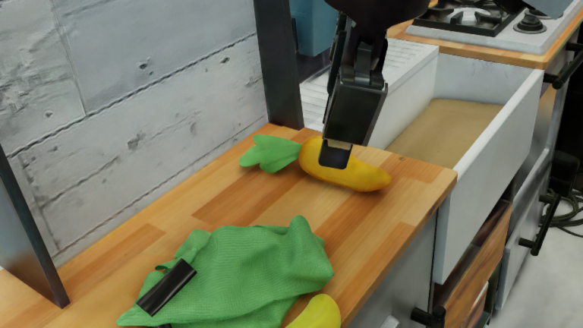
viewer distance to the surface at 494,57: 0.82 meters
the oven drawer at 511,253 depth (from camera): 1.01 meters
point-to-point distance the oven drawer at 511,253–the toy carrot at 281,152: 0.63 meters
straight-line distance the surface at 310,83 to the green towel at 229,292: 0.43 meters
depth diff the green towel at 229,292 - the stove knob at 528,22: -0.43 meters
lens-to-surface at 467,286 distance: 0.80 meters
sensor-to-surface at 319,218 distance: 0.52 meters
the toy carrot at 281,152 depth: 0.58 meters
